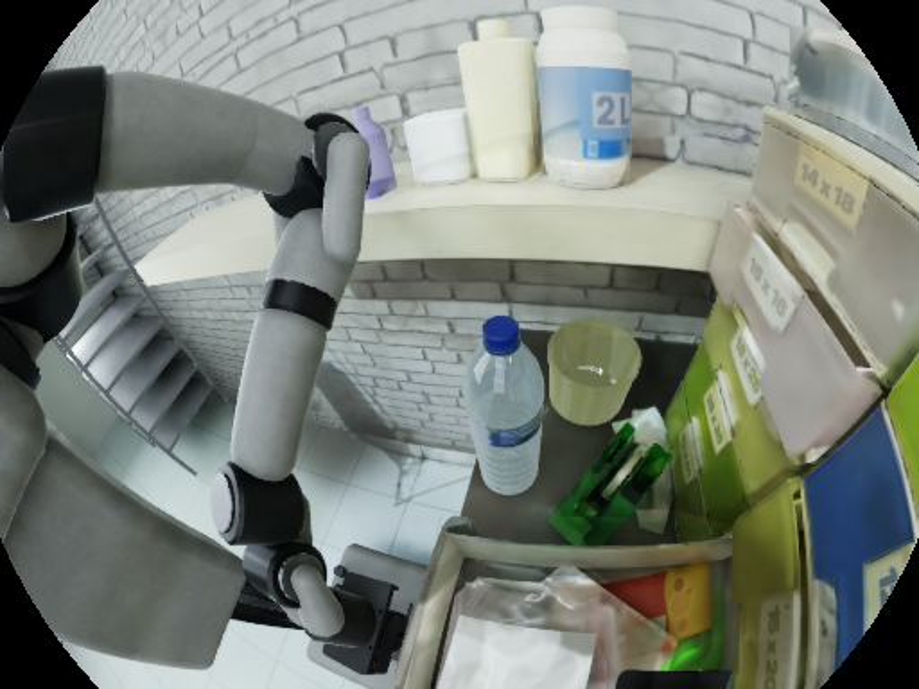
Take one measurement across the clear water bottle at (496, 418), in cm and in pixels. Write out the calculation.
Actual span ≈ 7.8 cm
Opposite edges: (468, 418), (541, 418)
Span in the image = 541 − 468 = 73 px
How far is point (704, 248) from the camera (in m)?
0.318
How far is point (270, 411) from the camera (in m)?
0.209
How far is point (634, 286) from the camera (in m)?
0.652
